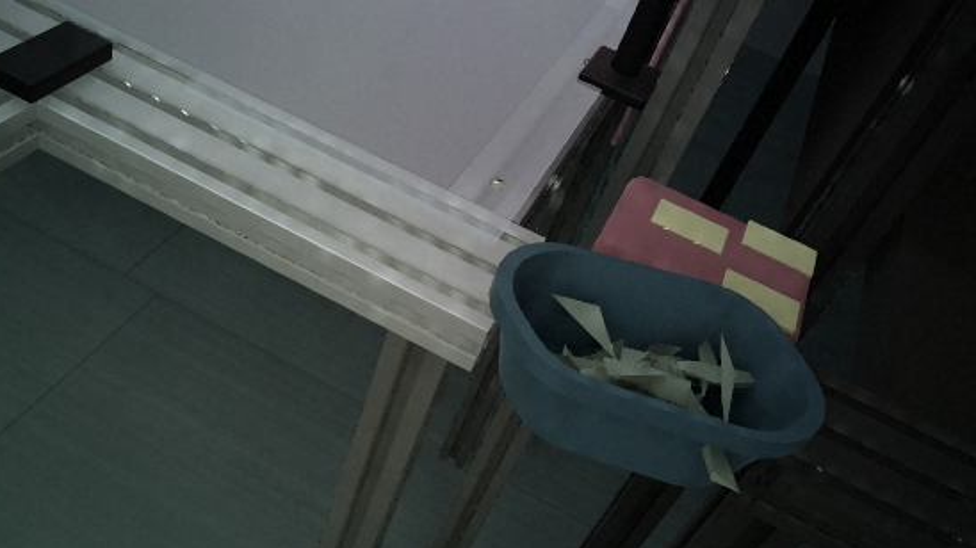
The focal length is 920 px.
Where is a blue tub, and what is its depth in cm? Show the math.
Pixel: (590, 370)
Edges: (500, 332), (824, 418)
Span in the image = √((824 − 500)² + (418 − 332)²) = 335 px
Actual span ≈ 13.5 cm
Distance from the camera = focal length × actual span / span in the image = 920 × 13.5 / 335 = 37.1 cm
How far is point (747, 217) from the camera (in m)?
2.020
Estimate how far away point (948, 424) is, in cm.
46.8
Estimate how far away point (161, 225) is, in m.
1.558
